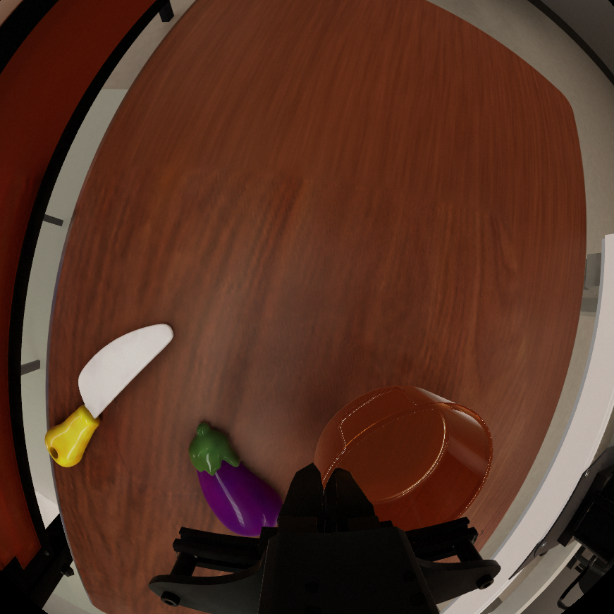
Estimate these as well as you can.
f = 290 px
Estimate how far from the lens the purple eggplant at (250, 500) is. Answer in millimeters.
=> approximately 129 mm
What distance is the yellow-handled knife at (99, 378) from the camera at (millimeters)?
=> approximately 127 mm
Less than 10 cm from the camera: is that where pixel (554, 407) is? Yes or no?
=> no
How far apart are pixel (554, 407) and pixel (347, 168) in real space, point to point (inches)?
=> approximately 10.1 in
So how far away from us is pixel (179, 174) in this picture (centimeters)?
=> approximately 13.0 cm
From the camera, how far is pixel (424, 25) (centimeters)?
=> approximately 13.9 cm
